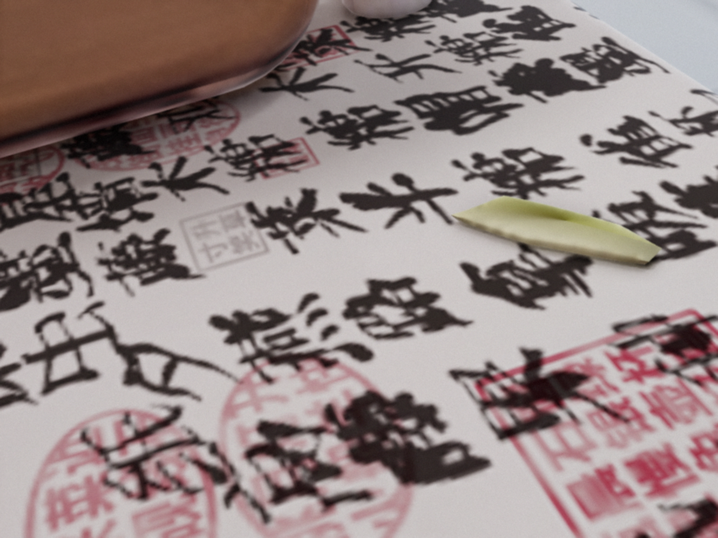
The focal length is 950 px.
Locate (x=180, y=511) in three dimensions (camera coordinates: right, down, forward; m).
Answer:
(-0.028, 0.039, 0.152)

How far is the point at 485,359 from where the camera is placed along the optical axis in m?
0.172

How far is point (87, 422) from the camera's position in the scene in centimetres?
17.0

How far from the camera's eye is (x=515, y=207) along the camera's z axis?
0.202 metres

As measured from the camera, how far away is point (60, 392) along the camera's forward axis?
0.177m

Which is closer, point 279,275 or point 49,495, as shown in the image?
point 49,495

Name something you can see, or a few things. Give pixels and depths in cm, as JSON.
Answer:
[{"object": "small green scrap", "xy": [567, 225], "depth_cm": 19.4}]

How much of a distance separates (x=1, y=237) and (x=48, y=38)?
0.048m

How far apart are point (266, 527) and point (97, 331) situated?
2.50 inches

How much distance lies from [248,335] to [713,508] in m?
0.089

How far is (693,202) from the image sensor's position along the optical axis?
7.98 inches

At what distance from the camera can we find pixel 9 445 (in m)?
0.167

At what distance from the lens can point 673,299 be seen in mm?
179

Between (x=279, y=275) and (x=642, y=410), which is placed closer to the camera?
(x=642, y=410)

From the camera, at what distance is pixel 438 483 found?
15.0cm

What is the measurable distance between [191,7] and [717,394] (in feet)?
0.496

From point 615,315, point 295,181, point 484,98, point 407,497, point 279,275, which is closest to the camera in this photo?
point 407,497

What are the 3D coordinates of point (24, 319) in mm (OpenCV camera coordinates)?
(-69, 10, 196)
